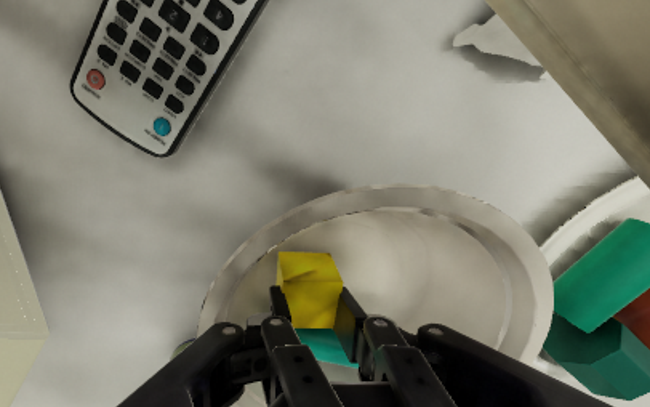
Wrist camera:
Input: How far away does pixel column 159, row 391 sit from the point where this was shot?
(A) 7.2 centimetres (B) 15.1 centimetres
Output: A
Input: How much farther off is the yellow cube at column 304, row 274 than the remote at column 136, row 77?
(A) 3.8 centimetres (B) 2.6 centimetres
Output: A
Input: Distance of pixel column 143, row 245 from camera < 12 centimetres?
(A) No (B) Yes
Output: A
Input: Is it the case that pixel column 497, row 311 lies farther from the camera than the green cylinder block at column 631, row 260?
(A) No (B) Yes
Output: A
Input: In the actual world, the green cylinder block at column 631, row 260 is how far from the remote at column 136, row 77?
(A) 52.0 centimetres (B) 107.8 centimetres (C) 25.1 centimetres
Output: C
Input: Looking at this photo, what's the depth of pixel column 234, row 90?
(A) 26.2 centimetres (B) 15.0 centimetres
Output: B
Input: Nearer to camera: pixel column 481, row 300, or pixel column 244, row 378?
(A) pixel column 481, row 300 (B) pixel column 244, row 378
Output: B
